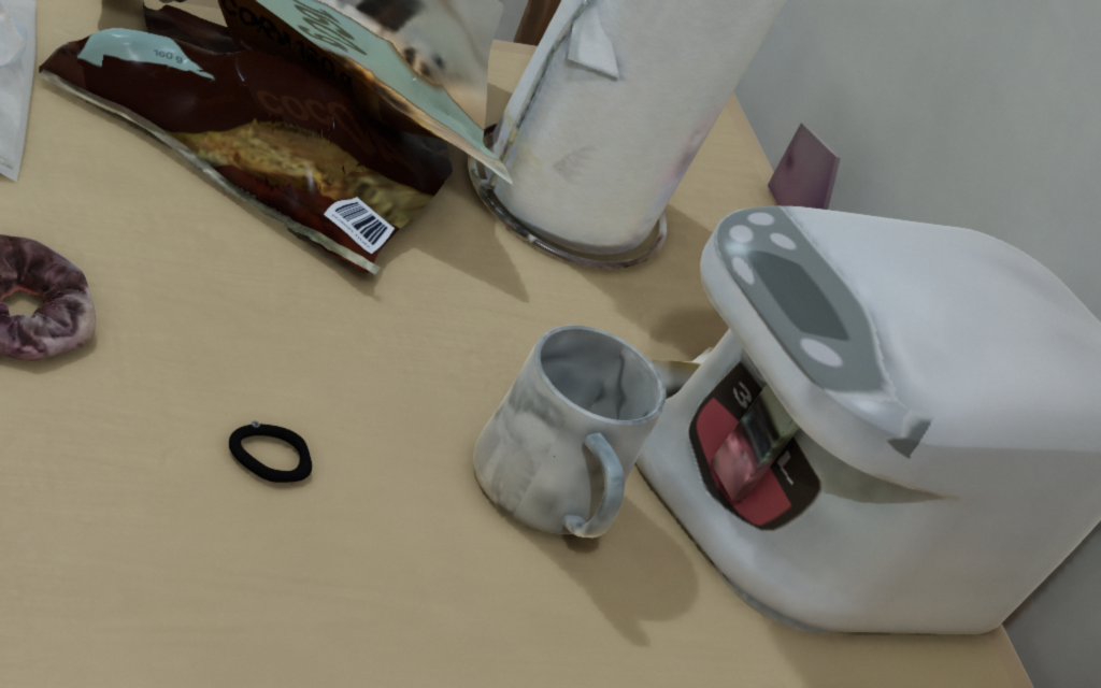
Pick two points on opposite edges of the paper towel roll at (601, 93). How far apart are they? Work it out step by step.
Actual size ~ 13.9 cm
Edges: (531, 58), (702, 144)
Size in pixels = sqrt((702 - 531)**2 + (144 - 58)**2) = 191 px
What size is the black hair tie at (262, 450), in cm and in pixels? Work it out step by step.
Actual size ~ 5.5 cm
Edges: (229, 443), (311, 462)
Size in pixels = sqrt((311 - 229)**2 + (462 - 443)**2) = 84 px
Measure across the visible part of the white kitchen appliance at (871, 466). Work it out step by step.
Actual size ~ 27.7 cm
Edges: (849, 631), (905, 220)
Size in pixels = sqrt((905 - 849)**2 + (631 - 220)**2) = 415 px
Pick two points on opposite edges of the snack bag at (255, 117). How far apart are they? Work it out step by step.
Actual size ~ 25.5 cm
Edges: (107, 29), (416, 214)
Size in pixels = sqrt((416 - 107)**2 + (214 - 29)**2) = 360 px
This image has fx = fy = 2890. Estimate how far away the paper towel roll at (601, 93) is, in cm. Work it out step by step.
Depth = focal length * actual size / size in pixels = 2890 * 13.9 / 191 = 210.3 cm
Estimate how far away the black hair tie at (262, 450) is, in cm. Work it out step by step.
Depth = focal length * actual size / size in pixels = 2890 * 5.5 / 84 = 189.2 cm
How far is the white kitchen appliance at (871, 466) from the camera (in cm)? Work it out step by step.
Depth = focal length * actual size / size in pixels = 2890 * 27.7 / 415 = 192.9 cm
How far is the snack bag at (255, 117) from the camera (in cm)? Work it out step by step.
Depth = focal length * actual size / size in pixels = 2890 * 25.5 / 360 = 204.7 cm
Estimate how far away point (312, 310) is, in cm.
197.5
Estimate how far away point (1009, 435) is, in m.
1.802
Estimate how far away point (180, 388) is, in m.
1.863
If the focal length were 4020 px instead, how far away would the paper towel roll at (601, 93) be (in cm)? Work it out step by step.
Depth = focal length * actual size / size in pixels = 4020 * 13.9 / 191 = 292.6 cm
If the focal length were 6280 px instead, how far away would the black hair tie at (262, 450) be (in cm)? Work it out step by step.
Depth = focal length * actual size / size in pixels = 6280 * 5.5 / 84 = 411.2 cm
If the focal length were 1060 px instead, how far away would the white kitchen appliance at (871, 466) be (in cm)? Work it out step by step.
Depth = focal length * actual size / size in pixels = 1060 * 27.7 / 415 = 70.8 cm
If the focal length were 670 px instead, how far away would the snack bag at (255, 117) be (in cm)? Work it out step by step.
Depth = focal length * actual size / size in pixels = 670 * 25.5 / 360 = 47.5 cm
